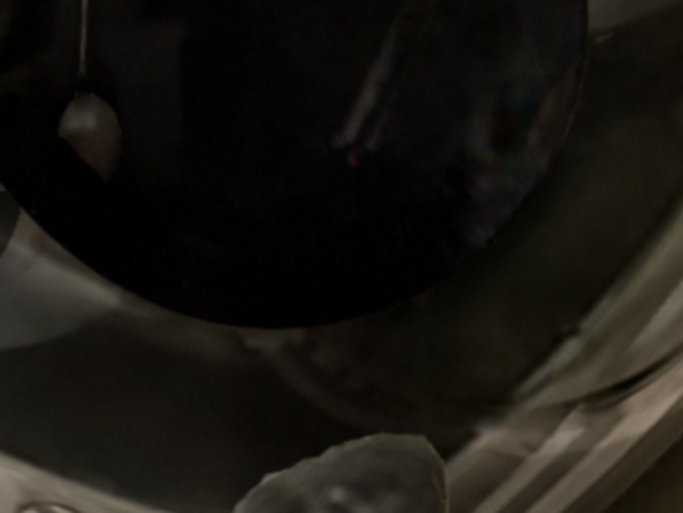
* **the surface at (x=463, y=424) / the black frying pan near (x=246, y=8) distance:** 177 millimeters
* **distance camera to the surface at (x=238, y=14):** 209 millimeters
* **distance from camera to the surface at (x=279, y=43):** 215 millimeters
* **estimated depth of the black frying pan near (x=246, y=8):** 208 millimeters
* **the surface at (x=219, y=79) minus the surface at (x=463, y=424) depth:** 39 millimeters
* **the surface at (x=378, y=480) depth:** 85 millimeters
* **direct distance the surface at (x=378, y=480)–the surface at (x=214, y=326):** 215 millimeters
